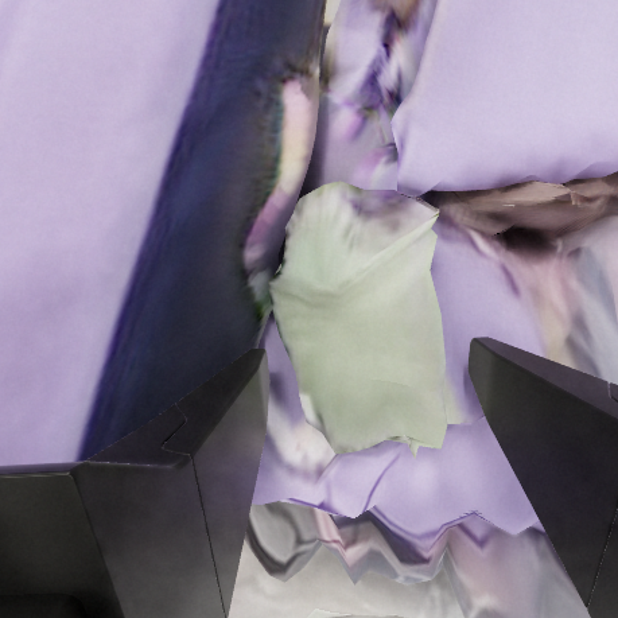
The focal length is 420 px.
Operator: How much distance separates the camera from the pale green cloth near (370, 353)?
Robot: It's roughly 10.8 centimetres from the lens.
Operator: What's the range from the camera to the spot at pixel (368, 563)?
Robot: The spot at pixel (368, 563) sits about 13.4 centimetres away.
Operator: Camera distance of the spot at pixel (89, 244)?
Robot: 8.0 centimetres or so.
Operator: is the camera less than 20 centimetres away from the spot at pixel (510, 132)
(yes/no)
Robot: Yes.
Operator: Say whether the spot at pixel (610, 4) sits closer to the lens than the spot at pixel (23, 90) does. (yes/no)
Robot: No.
